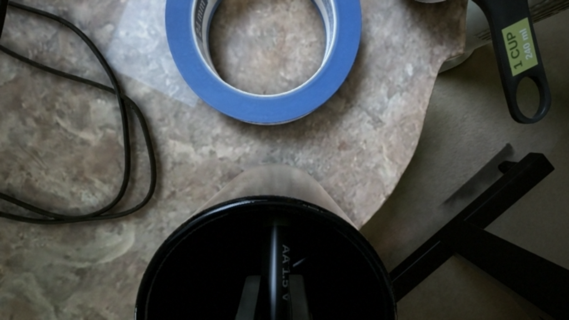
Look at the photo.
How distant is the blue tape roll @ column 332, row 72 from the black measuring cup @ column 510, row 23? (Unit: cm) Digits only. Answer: 9.5
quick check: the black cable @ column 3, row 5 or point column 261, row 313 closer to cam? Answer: point column 261, row 313
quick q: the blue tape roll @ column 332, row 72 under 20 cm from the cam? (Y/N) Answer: Y
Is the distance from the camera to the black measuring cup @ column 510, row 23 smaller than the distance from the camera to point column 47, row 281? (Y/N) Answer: Y
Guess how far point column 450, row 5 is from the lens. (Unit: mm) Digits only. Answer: 156
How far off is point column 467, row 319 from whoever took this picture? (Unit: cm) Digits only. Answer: 78.9
